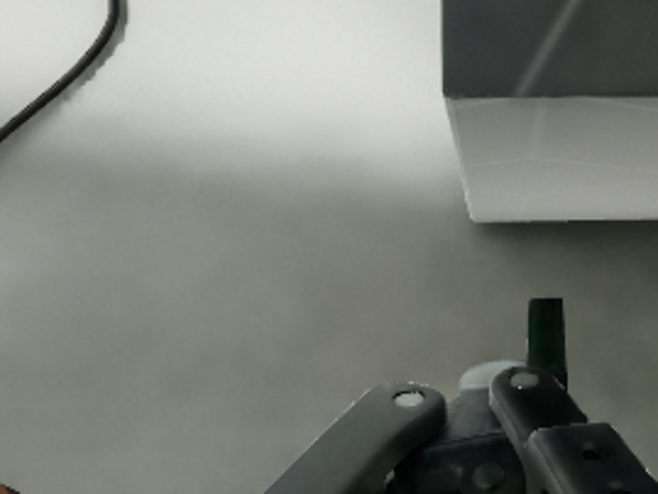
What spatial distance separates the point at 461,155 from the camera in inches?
6.19

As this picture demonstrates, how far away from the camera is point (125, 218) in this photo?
0.888 ft

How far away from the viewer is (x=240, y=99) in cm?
26.7

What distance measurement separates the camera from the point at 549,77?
4.62 inches

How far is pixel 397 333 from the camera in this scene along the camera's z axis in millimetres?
247

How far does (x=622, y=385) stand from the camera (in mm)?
229

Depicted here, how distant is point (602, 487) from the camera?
8.3 cm

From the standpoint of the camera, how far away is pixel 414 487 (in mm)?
119

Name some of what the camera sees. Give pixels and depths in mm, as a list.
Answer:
- keyboard cable (47, 96): 277 mm
